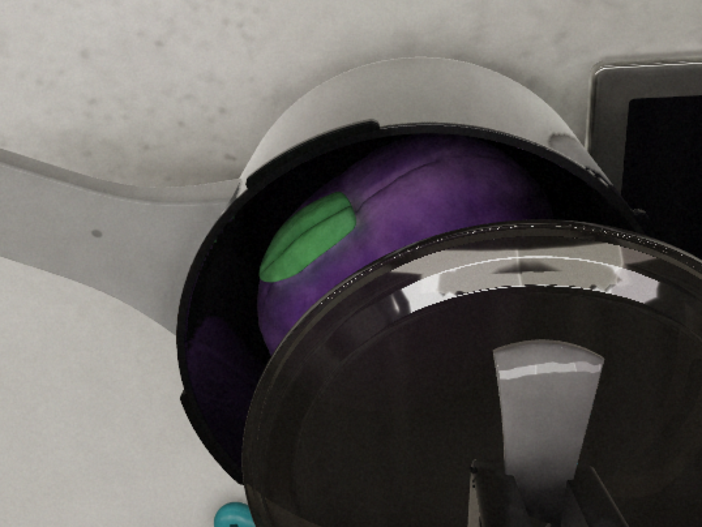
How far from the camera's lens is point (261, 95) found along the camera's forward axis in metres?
0.257

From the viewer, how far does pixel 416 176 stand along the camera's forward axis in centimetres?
22.0

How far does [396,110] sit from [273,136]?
4.5 centimetres

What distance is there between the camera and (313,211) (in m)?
0.225

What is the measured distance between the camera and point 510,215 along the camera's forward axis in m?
0.221

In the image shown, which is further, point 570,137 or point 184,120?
point 184,120

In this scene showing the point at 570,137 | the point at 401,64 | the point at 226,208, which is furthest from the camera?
the point at 401,64

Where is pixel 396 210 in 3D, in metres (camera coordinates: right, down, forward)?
(0.011, -0.013, 0.217)

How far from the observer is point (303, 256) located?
220mm

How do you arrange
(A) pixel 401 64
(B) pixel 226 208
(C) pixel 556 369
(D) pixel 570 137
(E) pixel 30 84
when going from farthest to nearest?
(E) pixel 30 84 > (A) pixel 401 64 > (D) pixel 570 137 > (B) pixel 226 208 > (C) pixel 556 369

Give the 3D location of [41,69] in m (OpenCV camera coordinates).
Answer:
(-0.091, -0.057, 0.256)

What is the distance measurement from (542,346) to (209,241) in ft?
0.249

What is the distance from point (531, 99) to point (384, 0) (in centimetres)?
5.1

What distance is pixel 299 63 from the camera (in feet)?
0.828

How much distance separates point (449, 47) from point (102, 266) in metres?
0.115

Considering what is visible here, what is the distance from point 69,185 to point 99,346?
117 mm

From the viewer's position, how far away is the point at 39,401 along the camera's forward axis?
1.017 feet

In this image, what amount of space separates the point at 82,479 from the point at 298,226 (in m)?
0.161

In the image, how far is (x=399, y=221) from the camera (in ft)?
0.706

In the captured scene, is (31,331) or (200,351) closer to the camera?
(200,351)

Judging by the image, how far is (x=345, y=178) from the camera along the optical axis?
234 millimetres

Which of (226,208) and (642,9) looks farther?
(642,9)

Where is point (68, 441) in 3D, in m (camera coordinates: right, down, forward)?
(-0.103, 0.065, 0.318)
